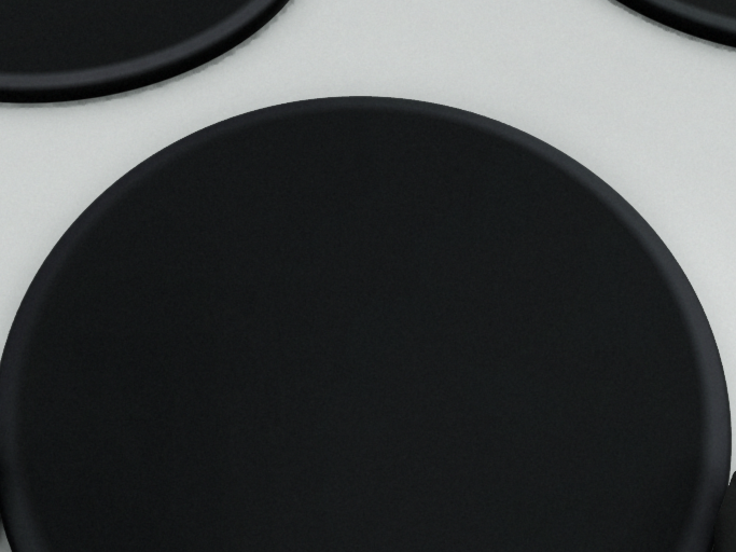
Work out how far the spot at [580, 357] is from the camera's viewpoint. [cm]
The spot at [580, 357] sits about 12.6 cm away.
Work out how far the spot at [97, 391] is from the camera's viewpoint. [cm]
The spot at [97, 391] sits about 12.1 cm away.
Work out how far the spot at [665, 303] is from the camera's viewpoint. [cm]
The spot at [665, 303] sits about 13.2 cm away.
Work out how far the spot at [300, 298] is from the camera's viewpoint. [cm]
The spot at [300, 298] sits about 13.1 cm away.
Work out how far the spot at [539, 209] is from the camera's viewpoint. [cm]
The spot at [539, 209] sits about 14.1 cm away.
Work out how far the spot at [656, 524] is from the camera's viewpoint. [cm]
The spot at [656, 524] sits about 11.2 cm away.
